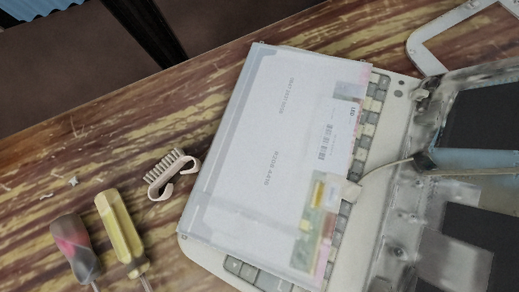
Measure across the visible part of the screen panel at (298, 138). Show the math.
True size ≈ 23.4 cm
Opposite edges: (247, 262), (332, 56)
Apparent size = √((332 - 247)² + (262 - 56)²) = 223 px
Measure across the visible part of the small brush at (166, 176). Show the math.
True size ≈ 6.0 cm
Opposite edges: (147, 194), (190, 155)
Apparent size = √((190 - 147)² + (194 - 155)²) = 58 px
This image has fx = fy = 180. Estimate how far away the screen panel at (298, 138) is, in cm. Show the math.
Depth = focal length · true size / apparent size = 180 · 23.4 / 223 = 18.9 cm
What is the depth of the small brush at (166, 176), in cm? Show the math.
Depth = focal length · true size / apparent size = 180 · 6.0 / 58 = 18.6 cm
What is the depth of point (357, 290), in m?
0.15
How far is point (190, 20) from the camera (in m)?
1.21
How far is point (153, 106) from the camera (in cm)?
23.2
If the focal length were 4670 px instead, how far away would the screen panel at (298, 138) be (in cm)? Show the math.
Depth = focal length · true size / apparent size = 4670 · 23.4 / 223 = 490.0 cm
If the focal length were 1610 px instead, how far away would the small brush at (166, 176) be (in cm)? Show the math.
Depth = focal length · true size / apparent size = 1610 · 6.0 / 58 = 166.6 cm
